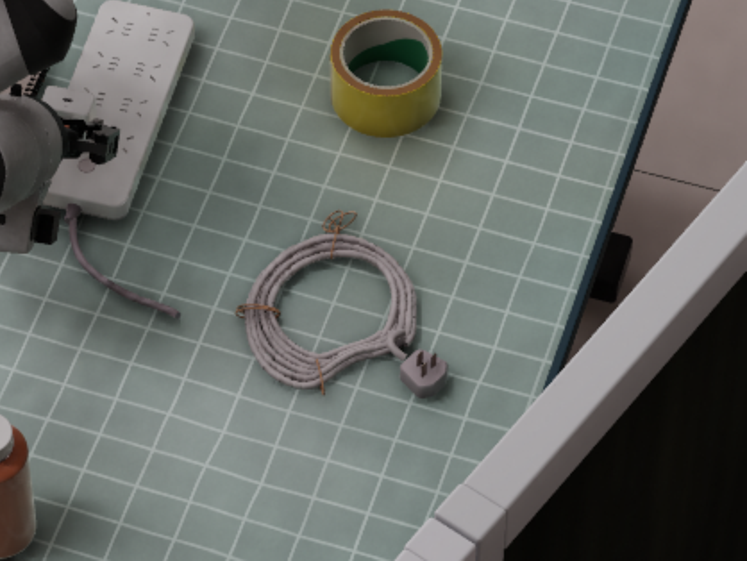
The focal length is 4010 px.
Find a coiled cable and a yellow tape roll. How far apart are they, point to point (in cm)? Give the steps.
Coiled cable: pixel (413, 374), depth ~ 341.4 cm
Yellow tape roll: pixel (401, 29), depth ~ 360.5 cm
Gap across the image ~ 29.8 cm
Depth gap = 360.5 - 341.4 = 19.1 cm
Straight-line distance = sqrt(gap across the image**2 + depth gap**2) = sqrt(29.8**2 + 19.1**2) = 35.4 cm
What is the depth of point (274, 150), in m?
3.591
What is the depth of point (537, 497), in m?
2.112
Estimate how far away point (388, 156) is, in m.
3.581
